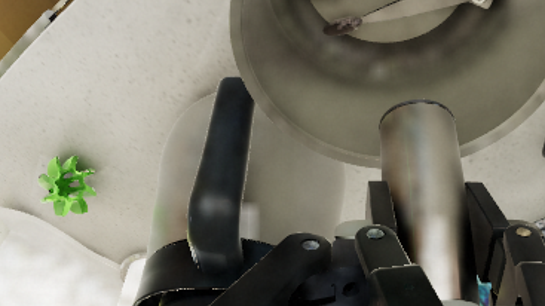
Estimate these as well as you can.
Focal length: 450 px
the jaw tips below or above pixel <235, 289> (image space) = above
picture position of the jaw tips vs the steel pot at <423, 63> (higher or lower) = lower
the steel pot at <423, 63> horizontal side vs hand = right
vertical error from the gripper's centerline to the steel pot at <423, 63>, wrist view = up 0.028 m
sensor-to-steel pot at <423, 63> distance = 0.321 m
